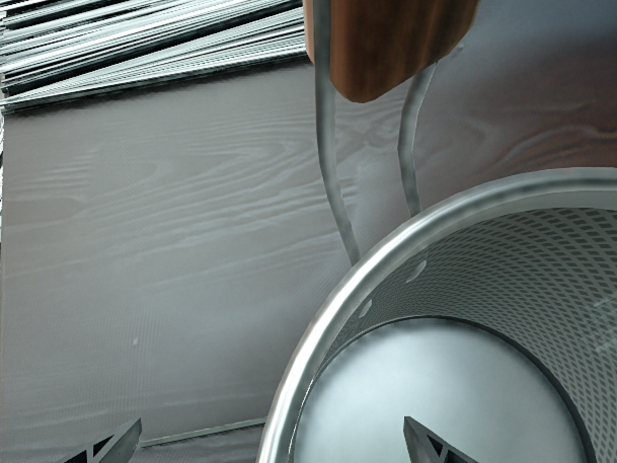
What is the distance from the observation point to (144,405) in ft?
1.011

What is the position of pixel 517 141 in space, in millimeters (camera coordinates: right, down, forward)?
(165, -71, 385)

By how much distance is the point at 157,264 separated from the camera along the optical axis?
0.340 meters

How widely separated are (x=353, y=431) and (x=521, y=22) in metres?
0.375

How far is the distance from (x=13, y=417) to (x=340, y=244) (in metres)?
0.238

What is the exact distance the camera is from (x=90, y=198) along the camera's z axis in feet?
1.169

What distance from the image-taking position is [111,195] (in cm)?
35.8

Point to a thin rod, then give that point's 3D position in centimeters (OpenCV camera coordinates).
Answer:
(164, 439), at (-8.9, 12.8, 29.9)

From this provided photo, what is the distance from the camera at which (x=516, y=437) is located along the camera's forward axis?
245mm

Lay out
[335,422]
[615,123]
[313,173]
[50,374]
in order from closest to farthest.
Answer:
[335,422] < [50,374] < [313,173] < [615,123]

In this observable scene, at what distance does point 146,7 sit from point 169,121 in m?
0.109

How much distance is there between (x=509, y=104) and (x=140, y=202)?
11.86 inches

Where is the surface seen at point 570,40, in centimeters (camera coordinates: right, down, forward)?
(22.8, -16.6, 42.3)

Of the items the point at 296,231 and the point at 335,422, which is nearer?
the point at 335,422

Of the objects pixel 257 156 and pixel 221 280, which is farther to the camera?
pixel 257 156

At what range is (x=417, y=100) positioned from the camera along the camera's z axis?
96 millimetres

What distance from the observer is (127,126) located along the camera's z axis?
1.241 ft

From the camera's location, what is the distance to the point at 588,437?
0.238 meters
